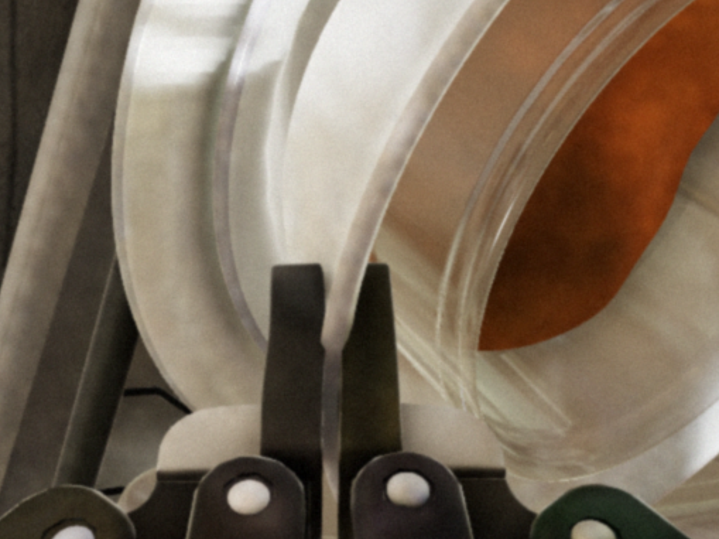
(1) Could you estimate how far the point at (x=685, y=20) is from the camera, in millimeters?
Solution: 185 millimeters
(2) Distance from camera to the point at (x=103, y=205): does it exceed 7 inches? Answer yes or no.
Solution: yes
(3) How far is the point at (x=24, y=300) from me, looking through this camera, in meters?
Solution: 0.251 meters
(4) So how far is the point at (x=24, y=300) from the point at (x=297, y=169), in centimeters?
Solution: 12.5 centimeters
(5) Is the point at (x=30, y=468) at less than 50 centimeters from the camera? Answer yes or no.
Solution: yes
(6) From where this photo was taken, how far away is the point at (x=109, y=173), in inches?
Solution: 10.4 inches
